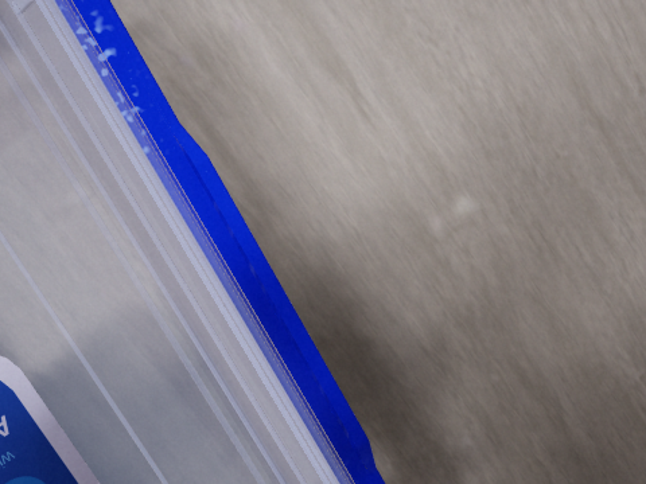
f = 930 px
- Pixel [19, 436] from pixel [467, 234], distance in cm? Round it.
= 15
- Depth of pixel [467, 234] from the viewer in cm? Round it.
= 28
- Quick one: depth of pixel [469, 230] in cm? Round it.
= 28
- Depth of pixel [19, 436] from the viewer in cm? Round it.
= 18
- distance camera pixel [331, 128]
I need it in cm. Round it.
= 26
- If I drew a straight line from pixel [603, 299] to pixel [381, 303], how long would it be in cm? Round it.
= 8
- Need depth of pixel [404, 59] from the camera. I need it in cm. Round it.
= 27
